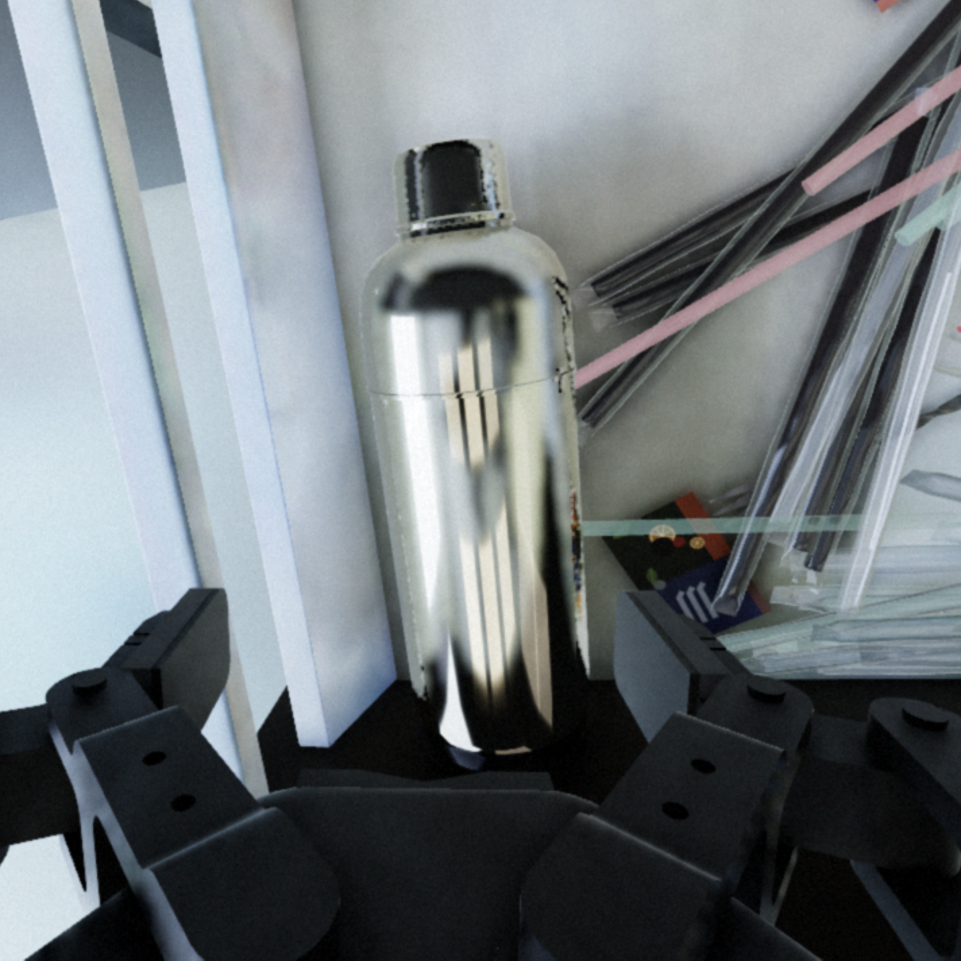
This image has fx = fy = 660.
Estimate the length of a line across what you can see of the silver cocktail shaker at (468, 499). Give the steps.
Real size ≈ 6.7 cm
Opposite edges: (386, 506), (580, 490)
Apparent size = √((580 − 386)² + (506 − 490)²) = 195 px
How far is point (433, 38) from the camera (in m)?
0.244
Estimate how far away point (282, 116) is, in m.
0.248
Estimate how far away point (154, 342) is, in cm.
18.0
